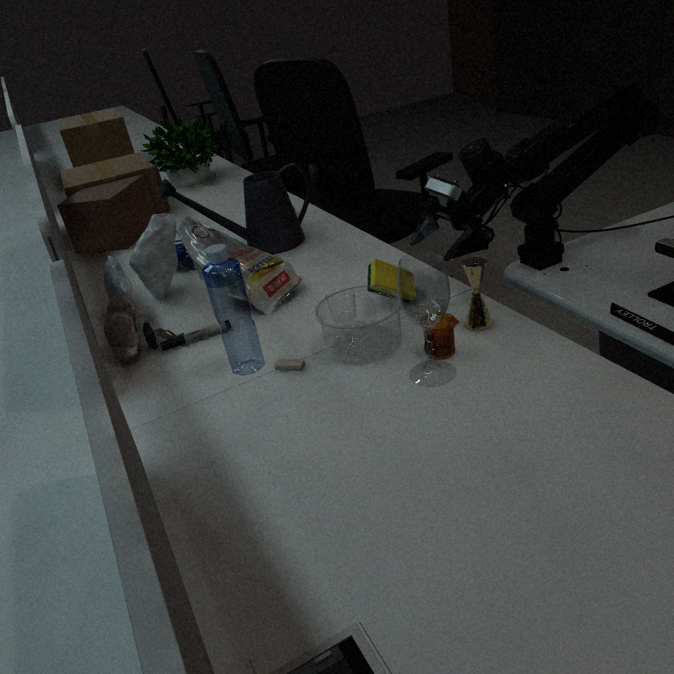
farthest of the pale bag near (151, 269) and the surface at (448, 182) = pale bag near (151, 269)
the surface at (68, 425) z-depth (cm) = 105.2
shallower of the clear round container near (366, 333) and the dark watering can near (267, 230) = clear round container
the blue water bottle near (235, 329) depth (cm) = 104.3
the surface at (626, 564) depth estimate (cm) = 64.5
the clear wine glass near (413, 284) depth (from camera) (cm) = 88.1
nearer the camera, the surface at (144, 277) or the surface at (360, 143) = surface at (144, 277)
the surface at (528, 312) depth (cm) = 255.5
